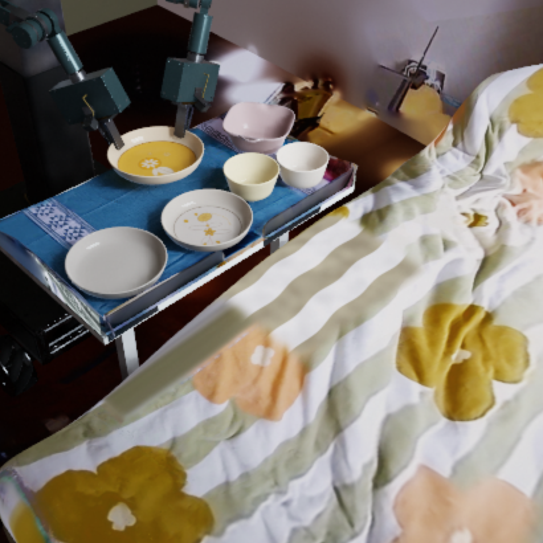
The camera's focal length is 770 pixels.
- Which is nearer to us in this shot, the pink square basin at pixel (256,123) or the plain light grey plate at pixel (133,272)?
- The plain light grey plate
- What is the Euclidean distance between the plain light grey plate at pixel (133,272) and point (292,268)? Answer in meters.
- About 0.40m
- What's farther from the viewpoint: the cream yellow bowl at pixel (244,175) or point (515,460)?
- The cream yellow bowl at pixel (244,175)
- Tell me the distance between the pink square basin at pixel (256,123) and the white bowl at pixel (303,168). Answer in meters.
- About 0.20m
